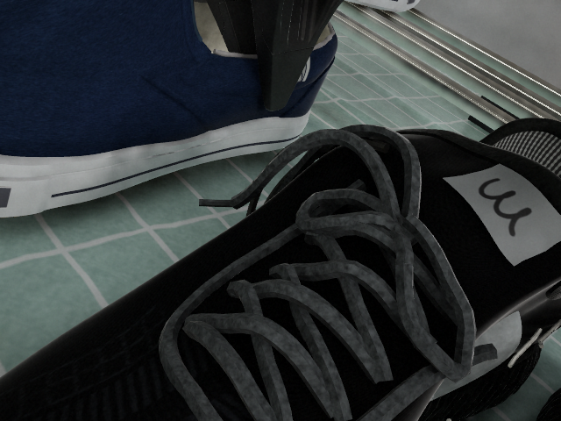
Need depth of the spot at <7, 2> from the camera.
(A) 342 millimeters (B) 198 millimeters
(B) 198 millimeters
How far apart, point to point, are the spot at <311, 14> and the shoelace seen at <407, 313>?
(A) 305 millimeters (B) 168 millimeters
(B) 168 millimeters
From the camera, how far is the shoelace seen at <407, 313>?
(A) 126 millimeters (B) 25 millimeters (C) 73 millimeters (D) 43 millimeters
(A) 126 millimeters
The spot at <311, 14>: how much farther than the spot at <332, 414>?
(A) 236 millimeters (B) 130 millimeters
(B) 130 millimeters
